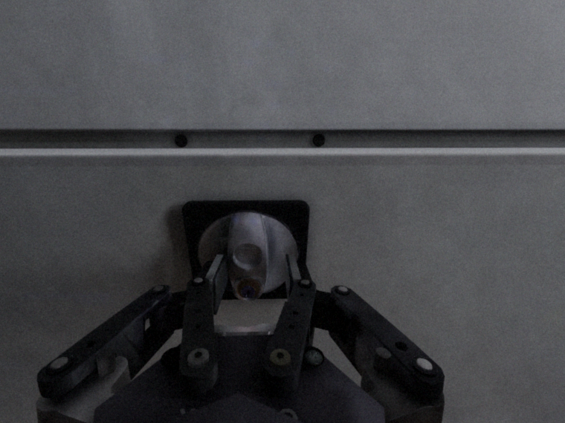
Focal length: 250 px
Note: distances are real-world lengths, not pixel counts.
Calculate the distance from the spot at pixel column 366, row 413 to the spot at pixel column 224, row 200. -> 5.1 inches.
Is the spot at pixel column 169, row 282 less than 12 inches from the camera? Write 1 for yes and 0 for no. -> 1
What's the distance to the spot at pixel column 105, row 151 from the camera position? -> 6.1 inches.
